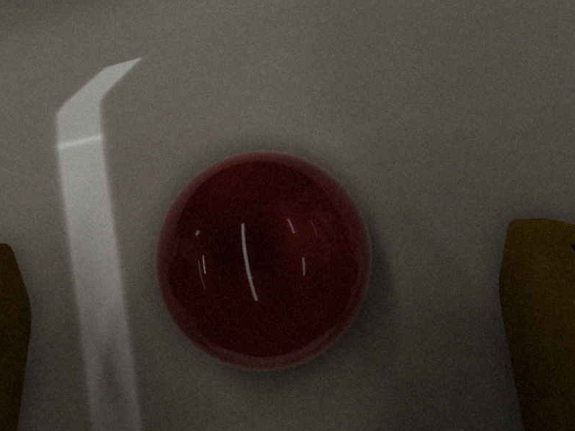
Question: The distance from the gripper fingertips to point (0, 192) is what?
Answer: Approximately 4.1 cm.

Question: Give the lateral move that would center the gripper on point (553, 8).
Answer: Right: 4.4 cm.

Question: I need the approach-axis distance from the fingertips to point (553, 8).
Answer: Approximately 3.2 cm.

